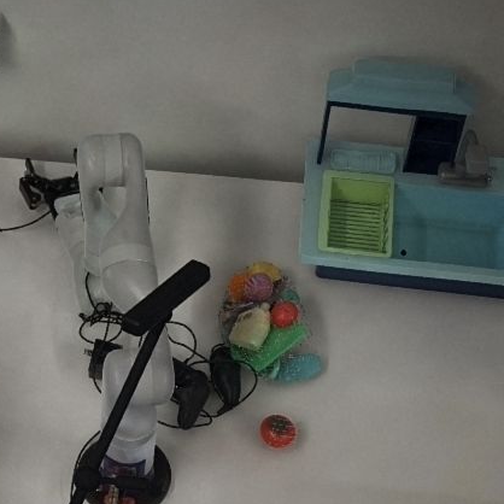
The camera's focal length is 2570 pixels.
What is the Euclidean distance between the toy dish rack at (x=334, y=188) and the black game controller at (x=187, y=396) (m)? Round it. Just the number.
0.5
Does the toy dish rack measure less than 0.05 m from side to side? (Y/N)
N
